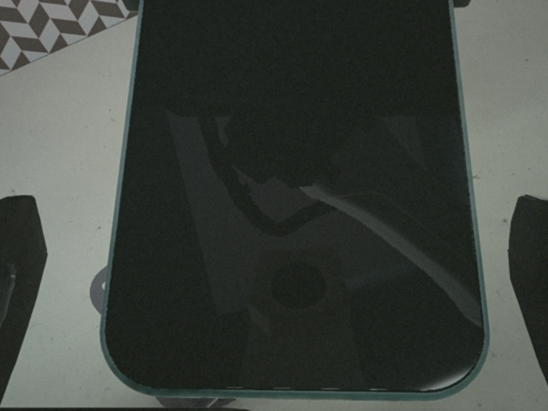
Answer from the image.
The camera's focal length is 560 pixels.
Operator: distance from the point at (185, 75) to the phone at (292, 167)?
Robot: 3 centimetres
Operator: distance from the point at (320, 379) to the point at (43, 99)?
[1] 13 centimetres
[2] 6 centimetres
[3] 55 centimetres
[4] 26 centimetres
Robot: 3
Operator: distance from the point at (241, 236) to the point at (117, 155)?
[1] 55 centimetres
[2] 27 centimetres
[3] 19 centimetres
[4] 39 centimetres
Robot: 4
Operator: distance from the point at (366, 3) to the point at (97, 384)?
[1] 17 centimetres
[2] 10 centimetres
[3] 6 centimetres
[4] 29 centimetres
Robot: 4
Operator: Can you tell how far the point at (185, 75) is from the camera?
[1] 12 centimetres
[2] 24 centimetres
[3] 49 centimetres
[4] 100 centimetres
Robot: 1
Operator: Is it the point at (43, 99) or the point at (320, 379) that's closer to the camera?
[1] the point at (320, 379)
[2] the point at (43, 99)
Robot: 1
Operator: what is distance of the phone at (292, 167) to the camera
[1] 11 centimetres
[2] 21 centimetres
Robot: 1
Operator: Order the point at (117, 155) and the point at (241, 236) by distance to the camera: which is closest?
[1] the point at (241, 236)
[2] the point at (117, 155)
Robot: 1
